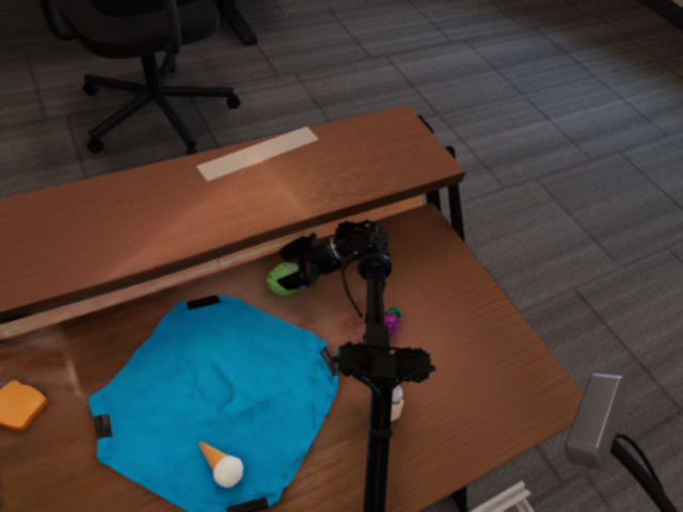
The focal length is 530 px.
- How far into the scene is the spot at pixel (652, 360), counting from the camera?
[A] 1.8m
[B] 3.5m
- [A] 1.8m
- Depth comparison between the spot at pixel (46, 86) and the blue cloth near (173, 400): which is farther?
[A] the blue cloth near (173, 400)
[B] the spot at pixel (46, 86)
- [B] the spot at pixel (46, 86)
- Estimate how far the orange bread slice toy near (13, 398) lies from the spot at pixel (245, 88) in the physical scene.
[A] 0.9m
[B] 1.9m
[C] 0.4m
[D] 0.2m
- [B] 1.9m
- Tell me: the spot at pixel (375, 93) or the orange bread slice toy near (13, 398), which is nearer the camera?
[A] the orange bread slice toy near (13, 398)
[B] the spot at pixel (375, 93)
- [A] the orange bread slice toy near (13, 398)
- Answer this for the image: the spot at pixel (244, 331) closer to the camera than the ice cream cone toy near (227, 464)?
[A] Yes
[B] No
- [B] No
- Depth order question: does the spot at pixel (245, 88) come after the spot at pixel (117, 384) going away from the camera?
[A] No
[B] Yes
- [B] Yes
